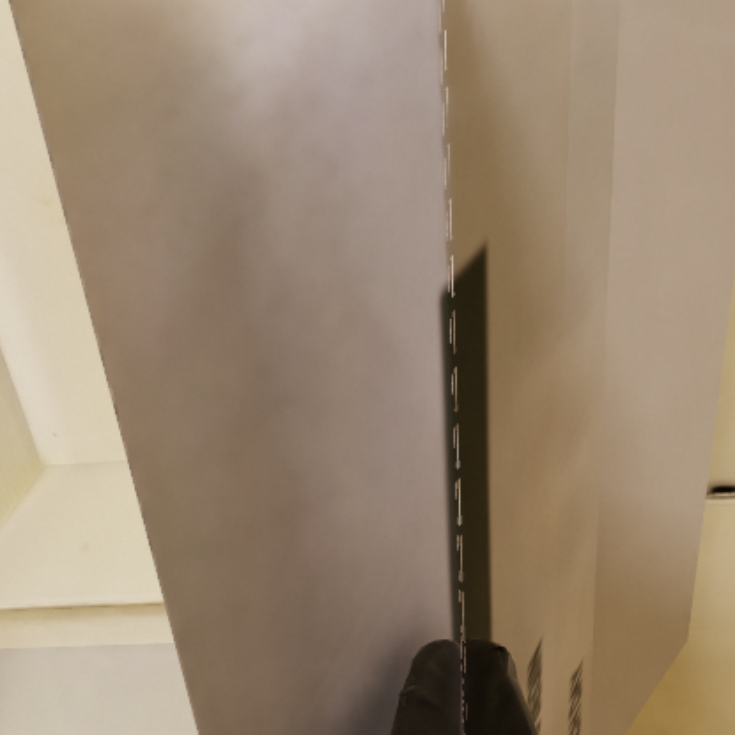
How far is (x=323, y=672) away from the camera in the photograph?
0.080 metres

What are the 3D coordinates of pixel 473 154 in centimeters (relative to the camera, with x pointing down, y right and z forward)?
(-2.0, 1.0, 8.4)

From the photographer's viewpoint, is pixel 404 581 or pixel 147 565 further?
pixel 147 565

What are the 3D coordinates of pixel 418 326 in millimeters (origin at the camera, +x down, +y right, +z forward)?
(-4, 5, 82)

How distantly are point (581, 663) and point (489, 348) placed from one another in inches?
4.07

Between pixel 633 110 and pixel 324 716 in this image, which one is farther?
pixel 633 110

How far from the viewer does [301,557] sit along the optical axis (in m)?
0.072

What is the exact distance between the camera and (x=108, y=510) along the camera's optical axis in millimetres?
397

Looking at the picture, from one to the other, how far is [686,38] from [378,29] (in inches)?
3.44

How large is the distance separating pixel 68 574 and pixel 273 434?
1.081ft

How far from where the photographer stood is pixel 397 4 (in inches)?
2.56

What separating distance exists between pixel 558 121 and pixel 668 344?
75 mm

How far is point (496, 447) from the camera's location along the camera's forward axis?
109mm

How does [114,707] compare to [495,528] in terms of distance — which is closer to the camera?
[495,528]

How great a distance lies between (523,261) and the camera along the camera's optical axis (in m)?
0.103

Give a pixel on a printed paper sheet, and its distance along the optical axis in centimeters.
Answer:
[305,238], 6.1 centimeters

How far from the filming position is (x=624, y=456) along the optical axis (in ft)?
0.546

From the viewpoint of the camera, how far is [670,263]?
0.509 ft
